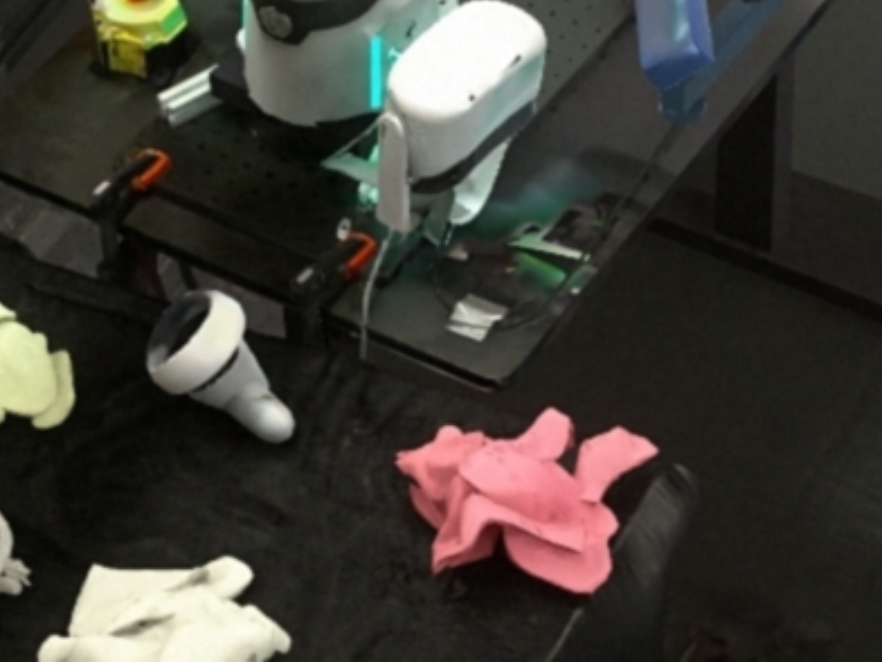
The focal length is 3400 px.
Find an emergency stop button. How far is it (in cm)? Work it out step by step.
Location: (158, 37)
Opposite edges: (94, 29), (184, 14)
Apparent span = √((184 - 94)² + (29 - 14)²) = 91 px
True span ≈ 8.5 cm
Distance = focal length × true span / apparent span = 3400 × 8.5 / 91 = 317.6 cm
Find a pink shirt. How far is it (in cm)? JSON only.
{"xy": [523, 491], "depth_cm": 271.5}
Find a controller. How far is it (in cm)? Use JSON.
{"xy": [205, 372], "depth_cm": 278.0}
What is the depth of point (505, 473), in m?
2.717
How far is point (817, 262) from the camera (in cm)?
421.6
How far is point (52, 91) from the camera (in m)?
3.231
